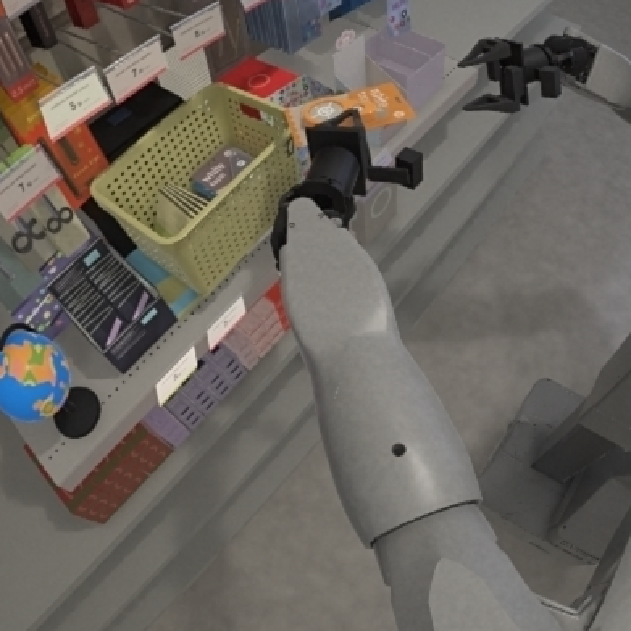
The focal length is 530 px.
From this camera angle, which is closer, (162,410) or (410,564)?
(410,564)

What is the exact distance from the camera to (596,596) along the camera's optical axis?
29.4 centimetres

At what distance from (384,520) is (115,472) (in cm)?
77.5

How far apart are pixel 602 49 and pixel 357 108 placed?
17.87 inches

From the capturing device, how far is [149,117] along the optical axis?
972 mm

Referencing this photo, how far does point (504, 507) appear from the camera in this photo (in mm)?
1506

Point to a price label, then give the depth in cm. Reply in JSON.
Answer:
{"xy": [210, 26], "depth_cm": 67.0}

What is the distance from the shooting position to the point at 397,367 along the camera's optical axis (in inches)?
16.13

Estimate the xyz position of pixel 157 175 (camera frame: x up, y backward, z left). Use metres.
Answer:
(0.237, -0.871, 0.280)

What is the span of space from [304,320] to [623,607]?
0.332 meters

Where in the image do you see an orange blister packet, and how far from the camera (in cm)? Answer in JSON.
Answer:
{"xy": [373, 104], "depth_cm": 65.9}

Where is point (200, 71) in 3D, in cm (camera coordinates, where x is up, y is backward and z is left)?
(48.1, -96.5, 24.0)

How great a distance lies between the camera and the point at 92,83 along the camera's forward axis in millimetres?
562

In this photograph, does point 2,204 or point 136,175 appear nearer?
point 2,204

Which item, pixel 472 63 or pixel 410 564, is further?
pixel 472 63

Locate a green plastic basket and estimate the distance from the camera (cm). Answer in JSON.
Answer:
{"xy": [186, 271], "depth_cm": 78.9}

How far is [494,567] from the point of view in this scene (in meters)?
0.306

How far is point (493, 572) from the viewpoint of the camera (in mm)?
302

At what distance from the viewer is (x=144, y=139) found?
80.9cm

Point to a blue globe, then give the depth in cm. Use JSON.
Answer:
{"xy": [36, 391], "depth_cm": 65.9}

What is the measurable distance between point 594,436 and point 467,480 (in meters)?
0.968
